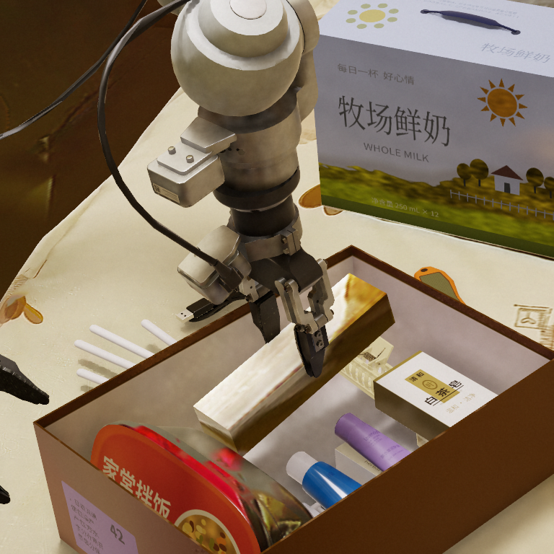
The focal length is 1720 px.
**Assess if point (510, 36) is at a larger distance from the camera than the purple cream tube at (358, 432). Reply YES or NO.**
YES

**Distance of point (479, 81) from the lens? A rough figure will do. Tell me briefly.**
The image puts point (479, 81) at a depth of 1.6 meters.

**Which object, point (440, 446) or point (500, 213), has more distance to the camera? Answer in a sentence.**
Between point (440, 446) and point (500, 213), the greater distance from the camera belongs to point (500, 213).

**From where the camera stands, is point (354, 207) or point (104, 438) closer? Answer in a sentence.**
Of the two, point (354, 207) and point (104, 438), the one nearest the camera is point (104, 438).

